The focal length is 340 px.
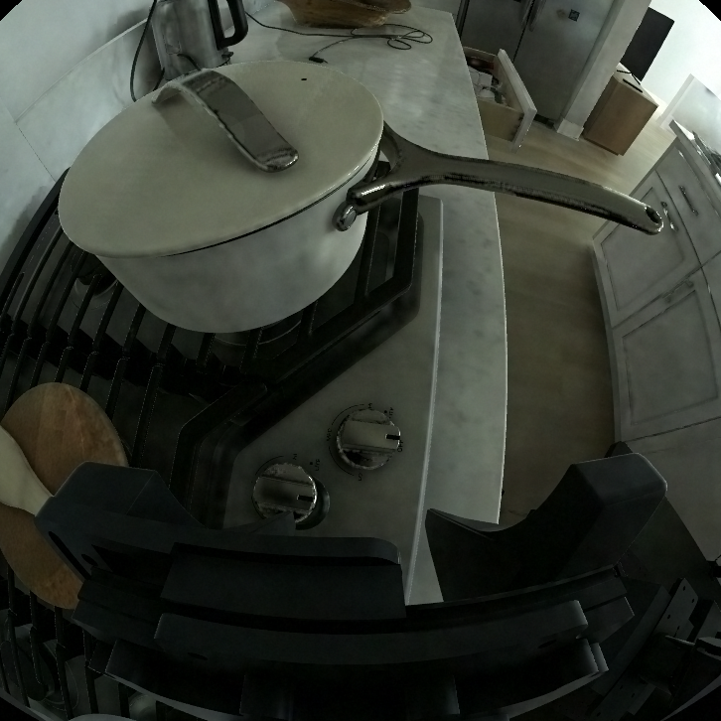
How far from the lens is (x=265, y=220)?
0.126 meters

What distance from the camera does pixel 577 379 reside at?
1323 mm

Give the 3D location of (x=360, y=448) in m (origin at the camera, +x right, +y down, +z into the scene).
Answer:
(0.000, 0.058, 0.222)

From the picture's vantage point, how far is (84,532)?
0.110ft

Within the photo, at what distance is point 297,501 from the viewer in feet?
0.640

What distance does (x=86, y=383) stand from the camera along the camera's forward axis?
21.4cm

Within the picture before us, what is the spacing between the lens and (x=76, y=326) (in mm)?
229

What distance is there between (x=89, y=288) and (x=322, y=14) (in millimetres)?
836

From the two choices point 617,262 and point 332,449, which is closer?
point 332,449

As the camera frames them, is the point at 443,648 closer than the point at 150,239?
Yes

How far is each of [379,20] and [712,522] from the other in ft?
5.480

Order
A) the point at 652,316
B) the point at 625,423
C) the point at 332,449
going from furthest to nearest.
the point at 625,423 > the point at 652,316 > the point at 332,449

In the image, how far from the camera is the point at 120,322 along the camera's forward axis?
301 millimetres

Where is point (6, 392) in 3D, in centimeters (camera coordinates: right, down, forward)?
(-41.8, 3.5, 25.2)

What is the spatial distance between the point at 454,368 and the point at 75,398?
1.017 ft

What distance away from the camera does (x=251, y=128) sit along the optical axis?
0.429ft

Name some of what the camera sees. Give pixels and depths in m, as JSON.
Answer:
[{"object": "black stove grate", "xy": [234, 411], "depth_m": 0.219}, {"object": "pot lid", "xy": [173, 192], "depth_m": 0.129}]

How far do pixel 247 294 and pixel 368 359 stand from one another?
124 millimetres
